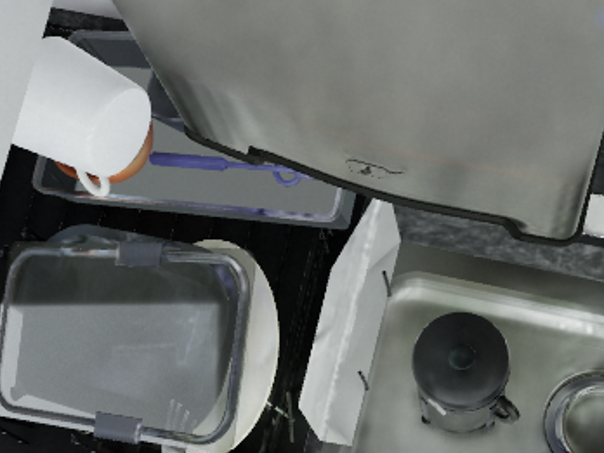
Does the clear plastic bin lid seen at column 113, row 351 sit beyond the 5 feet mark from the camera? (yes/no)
no
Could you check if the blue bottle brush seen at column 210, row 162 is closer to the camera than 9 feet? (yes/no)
yes
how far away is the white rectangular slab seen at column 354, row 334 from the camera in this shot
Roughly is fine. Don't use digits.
four feet
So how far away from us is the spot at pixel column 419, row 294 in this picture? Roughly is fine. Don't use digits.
five feet
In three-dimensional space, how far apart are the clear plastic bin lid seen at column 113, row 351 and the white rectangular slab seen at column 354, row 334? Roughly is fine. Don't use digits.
one foot
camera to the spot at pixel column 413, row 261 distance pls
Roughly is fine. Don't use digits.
five feet
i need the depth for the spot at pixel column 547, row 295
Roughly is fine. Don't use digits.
five feet
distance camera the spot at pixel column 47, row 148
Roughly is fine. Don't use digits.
four feet
